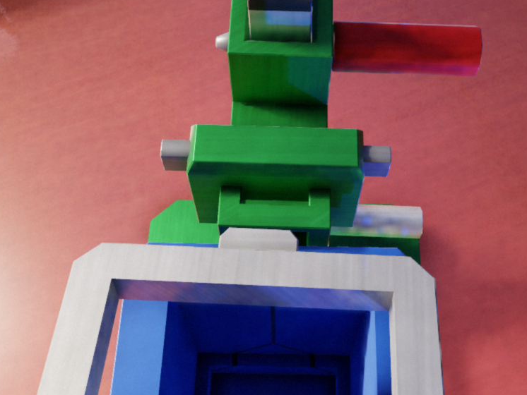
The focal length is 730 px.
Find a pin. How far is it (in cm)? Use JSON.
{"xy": [364, 43], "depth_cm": 17.6}
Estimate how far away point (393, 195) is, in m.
0.327
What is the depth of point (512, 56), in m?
0.366
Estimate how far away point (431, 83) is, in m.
0.357
